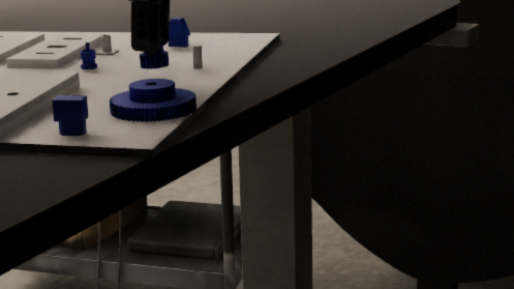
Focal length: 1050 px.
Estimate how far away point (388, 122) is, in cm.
220.4
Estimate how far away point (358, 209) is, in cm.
229.0
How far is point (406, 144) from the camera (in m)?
2.198
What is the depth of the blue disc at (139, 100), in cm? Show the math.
Real size ≈ 6.3 cm
Opposite edges: (109, 100), (196, 100)
Size in the image = 196 - 109 = 87 px
Depth = focal length * real size / size in the image = 1050 * 6.3 / 87 = 76.0 cm
